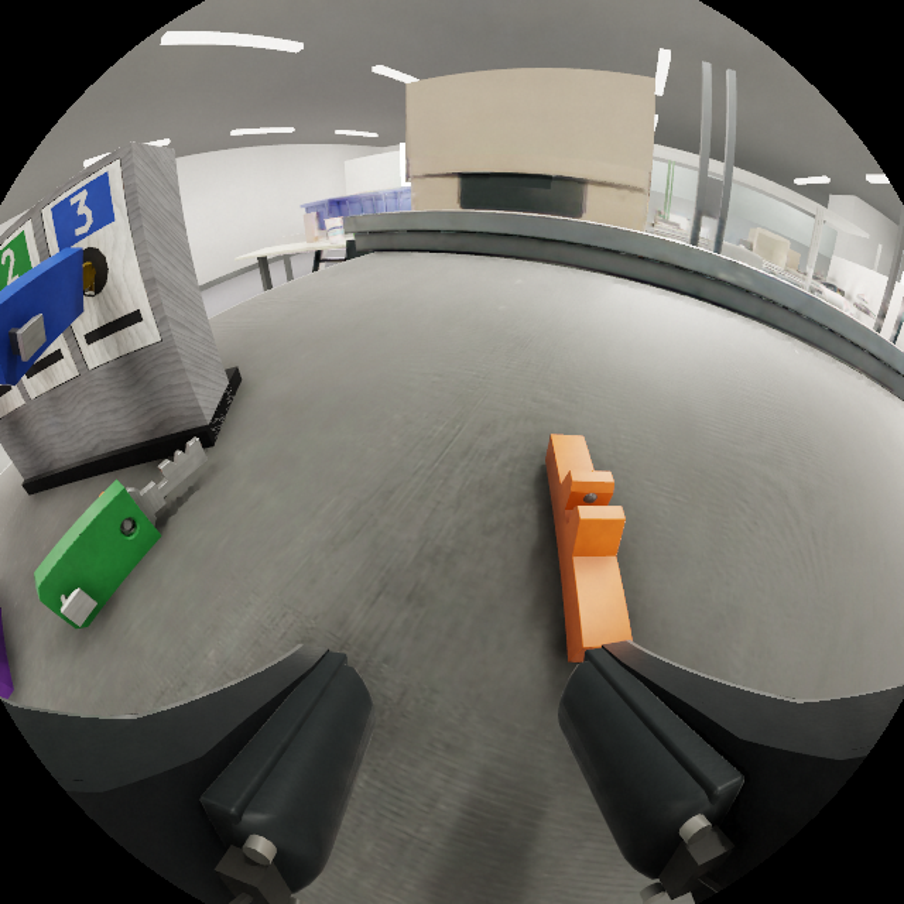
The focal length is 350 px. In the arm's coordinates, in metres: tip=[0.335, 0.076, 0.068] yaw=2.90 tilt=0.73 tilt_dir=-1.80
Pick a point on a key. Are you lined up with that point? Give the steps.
Key: at (170, 472)
Spot straight below the gripper: (464, 716)
Offset right in the picture: about -0.138 m
Offset up in the picture: about 0.080 m
Picture right, in the arm's axes = (cos(yaw), sin(yaw)) = (cos(2.90), sin(2.90)) = (-0.971, 0.239)
Picture up, in the arm's axes = (-sin(yaw), cos(yaw)) = (-0.239, -0.971)
Move = offset right * picture right + offset up * picture up = -0.138 * (-0.971, 0.239) + 0.080 * (-0.239, -0.971) = (0.115, -0.111) m
New position = tip + move = (0.335, 0.076) + (0.115, -0.111) = (0.450, -0.035) m
Distance to move = sqrt(0.115^2 + (-0.111)^2) = 0.160 m
Lined up (within 0.02 m)? 0.160 >= 0.02, so no
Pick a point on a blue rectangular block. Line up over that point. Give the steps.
Blue rectangular block: at (78, 305)
Spot straight below the gripper: (464, 716)
Offset right in the picture: about -0.180 m
Offset up in the picture: about 0.100 m
Picture right, in the arm's axes = (cos(yaw), sin(yaw)) = (cos(2.90), sin(2.90)) = (-0.971, 0.239)
Picture up, in the arm's axes = (-sin(yaw), cos(yaw)) = (-0.239, -0.971)
Move = offset right * picture right + offset up * picture up = -0.180 * (-0.971, 0.239) + 0.100 * (-0.239, -0.971) = (0.151, -0.140) m
New position = tip + move = (0.335, 0.076) + (0.151, -0.140) = (0.486, -0.064) m
Distance to move = sqrt(0.151^2 + (-0.140)^2) = 0.206 m
Lined up already (within 0.02 m)? 0.206 >= 0.02, so no
